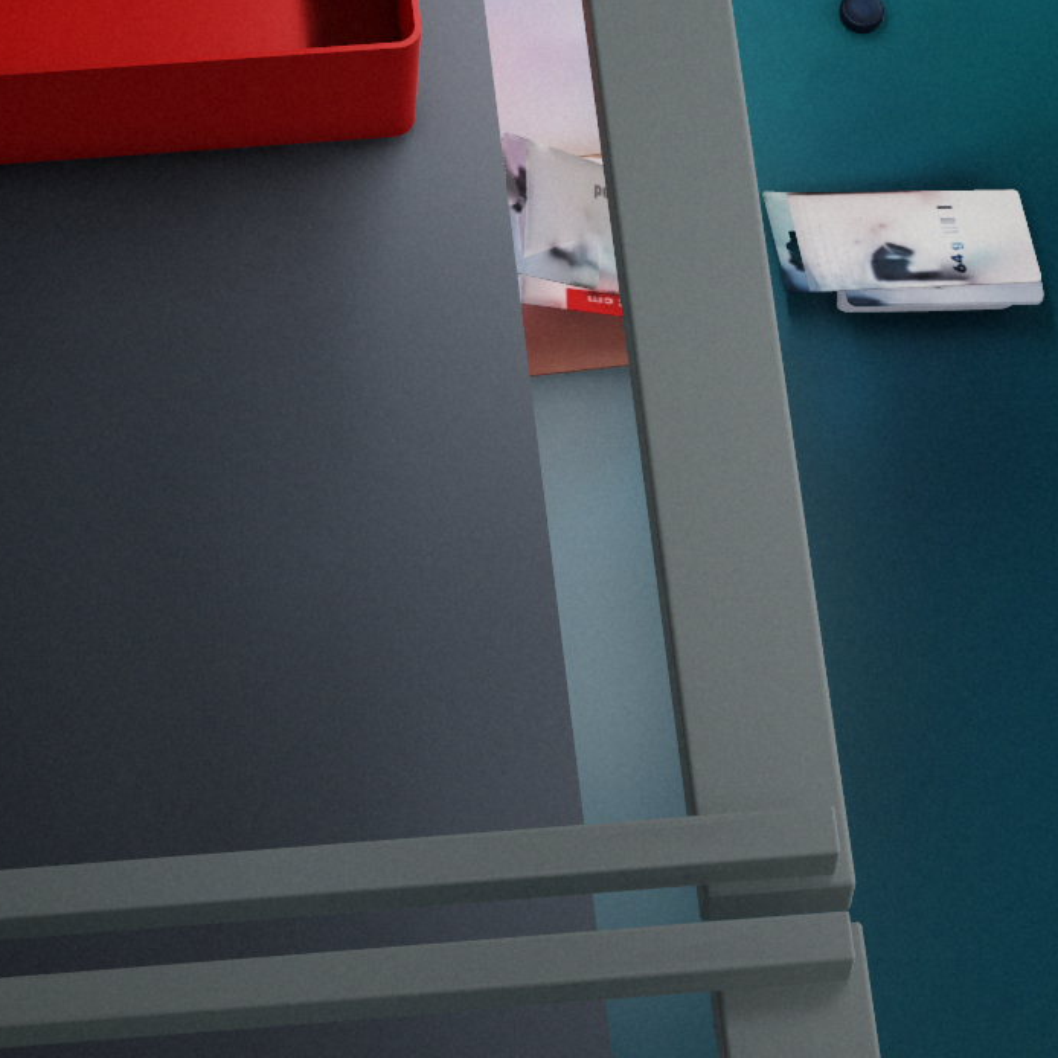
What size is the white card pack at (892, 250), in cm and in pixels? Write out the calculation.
Actual size: about 17.6 cm
Edges: (777, 252), (1033, 249)
Size in the image = sqrt((1033 - 777)^2 + (252 - 249)^2) = 256 px
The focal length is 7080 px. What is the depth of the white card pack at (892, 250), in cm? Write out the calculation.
Distance from the camera = focal length * actual size / size in the image = 7080 * 17.6 / 256 = 486.8 cm
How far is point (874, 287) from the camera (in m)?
4.85
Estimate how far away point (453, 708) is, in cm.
426.3
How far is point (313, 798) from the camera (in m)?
4.23
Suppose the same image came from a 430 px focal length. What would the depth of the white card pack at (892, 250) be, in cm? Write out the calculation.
Distance from the camera = focal length * actual size / size in the image = 430 * 17.6 / 256 = 29.6 cm
